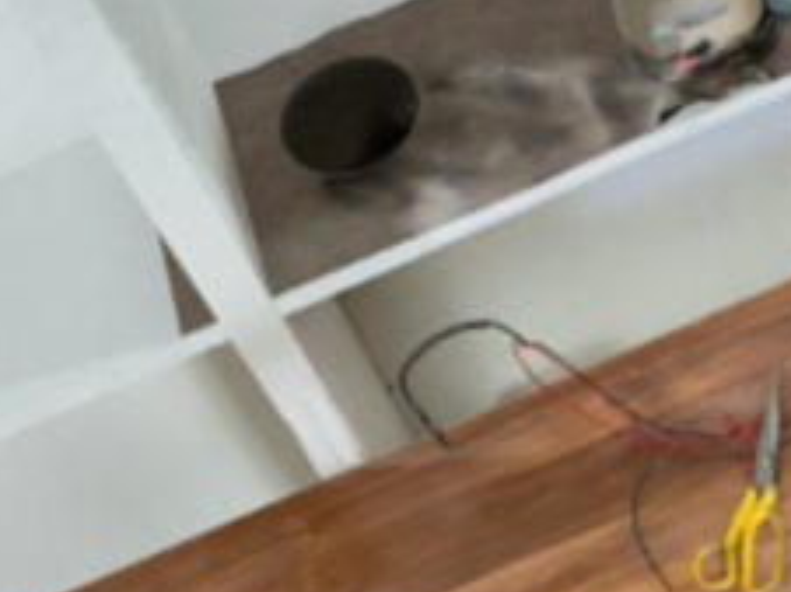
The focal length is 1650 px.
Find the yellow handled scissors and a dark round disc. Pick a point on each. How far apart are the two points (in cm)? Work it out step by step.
Yellow handled scissors: pixel (771, 481), depth ~ 130.8 cm
Dark round disc: pixel (330, 113), depth ~ 132.4 cm
Gap across the image ~ 46.0 cm
Depth gap = 132.4 - 130.8 = 1.6 cm
Straight-line distance = sqrt(gap across the image**2 + depth gap**2) = sqrt(46.0**2 + 1.6**2) = 46.0 cm
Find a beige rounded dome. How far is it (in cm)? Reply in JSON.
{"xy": [677, 8], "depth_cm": 125.8}
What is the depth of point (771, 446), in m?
1.33
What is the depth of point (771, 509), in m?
1.29
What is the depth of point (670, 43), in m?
1.28
